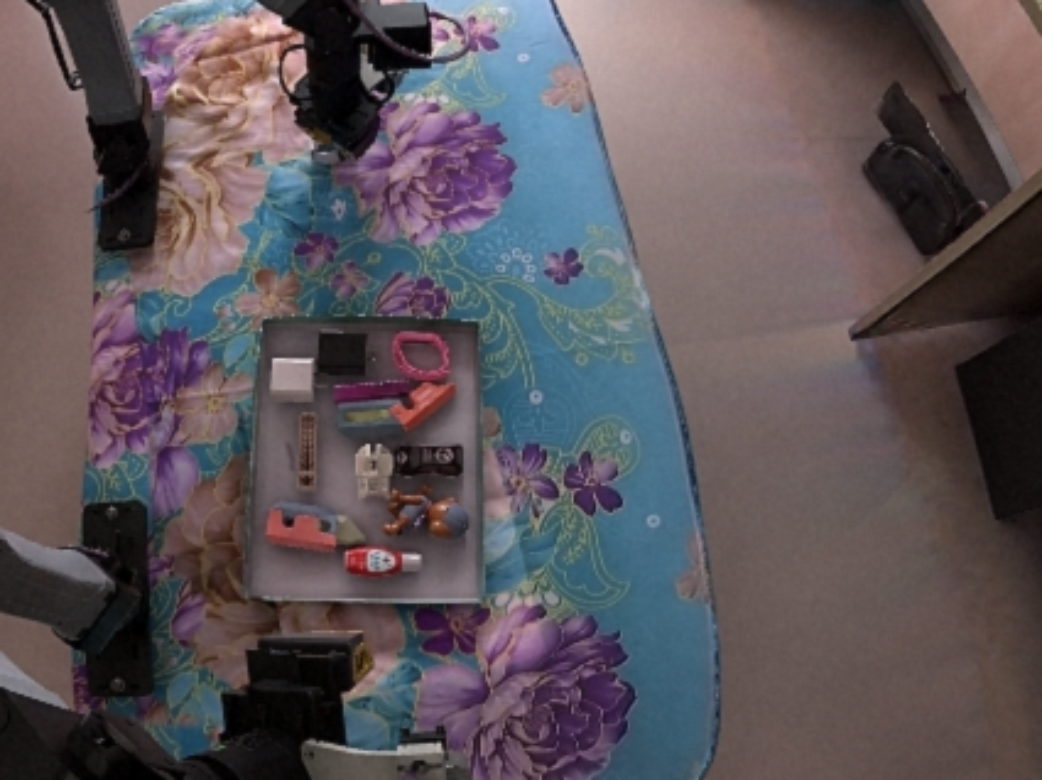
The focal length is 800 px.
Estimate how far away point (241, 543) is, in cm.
79.0
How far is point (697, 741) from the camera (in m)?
0.744
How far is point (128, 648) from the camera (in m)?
0.732
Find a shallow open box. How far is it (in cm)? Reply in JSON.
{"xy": [312, 572], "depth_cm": 78.4}
